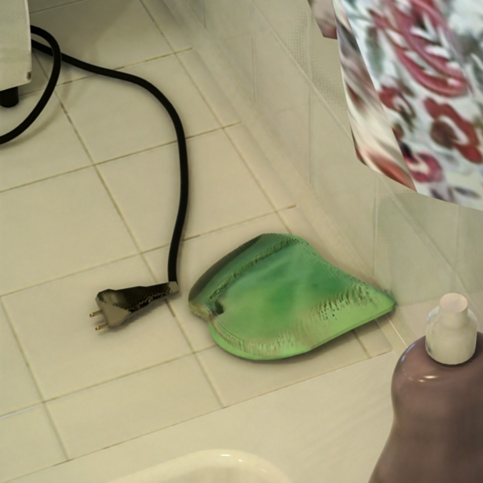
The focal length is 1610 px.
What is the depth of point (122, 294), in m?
1.145
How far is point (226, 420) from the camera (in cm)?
108.4
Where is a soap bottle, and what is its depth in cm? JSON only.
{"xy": [456, 441], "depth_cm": 85.5}
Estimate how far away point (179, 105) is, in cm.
133.6
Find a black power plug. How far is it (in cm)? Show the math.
Position in the image: (125, 299)
Endpoints: (89, 314), (177, 285)
Span in pixels = sqrt((177 - 89)^2 + (314 - 285)^2) = 93 px
Actual span ≈ 6.9 cm
Distance from the camera = focal length * actual span / span in pixels = 1610 * 6.9 / 93 = 119.5 cm
